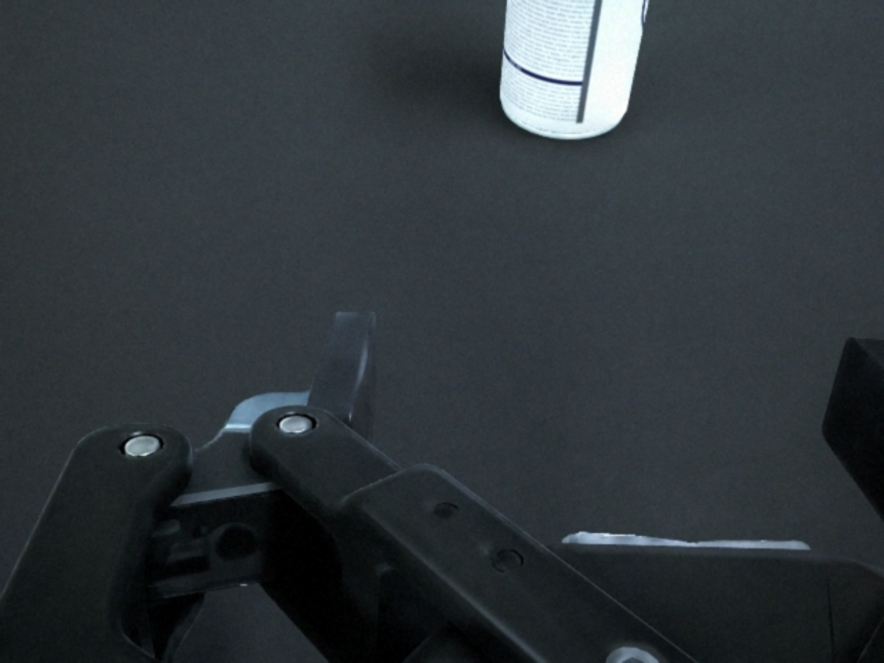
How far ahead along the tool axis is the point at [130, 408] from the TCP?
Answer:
0.080 m
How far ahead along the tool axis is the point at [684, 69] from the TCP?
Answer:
0.291 m
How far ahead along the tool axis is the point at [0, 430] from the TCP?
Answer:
0.071 m
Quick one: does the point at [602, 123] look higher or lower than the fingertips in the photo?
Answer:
Higher
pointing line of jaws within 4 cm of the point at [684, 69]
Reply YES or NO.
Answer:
NO
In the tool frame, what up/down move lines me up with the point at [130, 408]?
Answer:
0.066 m down
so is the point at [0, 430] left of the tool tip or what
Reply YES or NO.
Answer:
YES
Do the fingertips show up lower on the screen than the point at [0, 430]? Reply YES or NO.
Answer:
NO
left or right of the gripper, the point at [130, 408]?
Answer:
Left
